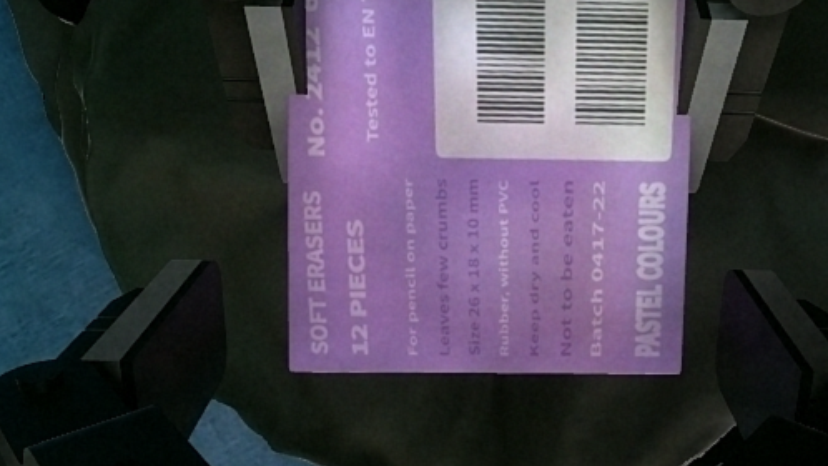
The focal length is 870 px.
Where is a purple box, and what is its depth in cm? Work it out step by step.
Pixel: (502, 110)
Edges: (288, 153), (689, 168)
Apparent span = √((689 - 288)² + (168 - 153)²) = 401 px
True span ≈ 6.1 cm
Distance = focal length · true span / apparent span = 870 · 6.1 / 401 = 13.2 cm
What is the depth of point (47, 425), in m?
0.10
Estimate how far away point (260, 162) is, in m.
0.27
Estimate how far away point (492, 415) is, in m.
0.27
